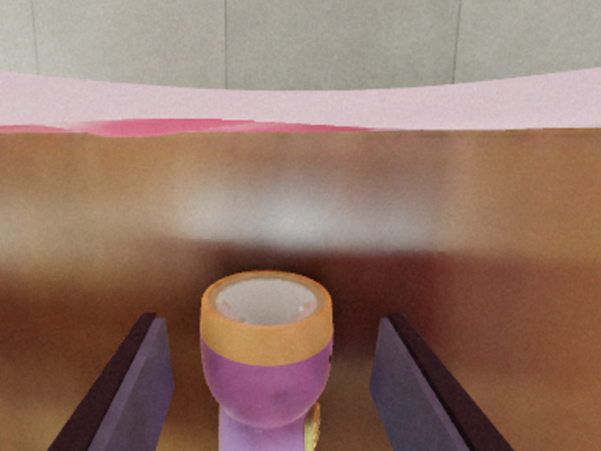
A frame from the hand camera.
(1) Taking 19 cm as the threshold, is the purple flashlight @ (259, 378) beyond it from the camera? (yes/no)
Solution: no
(2) How far from the camera would you say pixel (7, 22) is (cm)?
Solution: 73.6
(3) Estimate how far from the lens pixel (311, 367) is. In cm, please.
Solution: 8.7
(4) Tell me if pixel (400, 241) is beyond 7 cm from the camera. (yes/no)
Solution: yes
(5) Which one is less deep in the scene, pixel (486, 74) or pixel (470, 317)?
Solution: pixel (470, 317)
(6) distance from camera to pixel (217, 14) (cm)?
Solution: 76.2
(7) Let me know the depth of pixel (375, 178). In cm, please.
Solution: 11.8
(8) Measure the straight-line distance from the purple flashlight @ (259, 378) to pixel (311, 367). In cm, please.
Solution: 1.5
